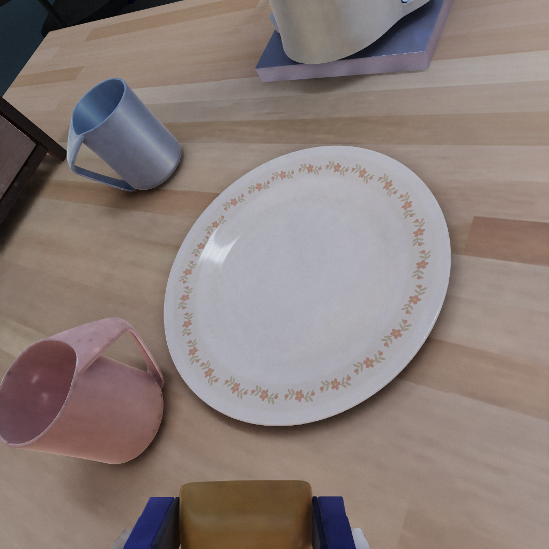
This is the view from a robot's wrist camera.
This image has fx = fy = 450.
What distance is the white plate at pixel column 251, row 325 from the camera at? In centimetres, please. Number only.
38.1
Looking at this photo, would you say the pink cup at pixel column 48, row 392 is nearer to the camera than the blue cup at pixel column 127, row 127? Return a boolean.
true
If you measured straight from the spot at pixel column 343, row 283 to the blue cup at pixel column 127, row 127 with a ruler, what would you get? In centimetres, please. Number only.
28.7
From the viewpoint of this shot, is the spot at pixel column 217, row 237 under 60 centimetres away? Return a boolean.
true
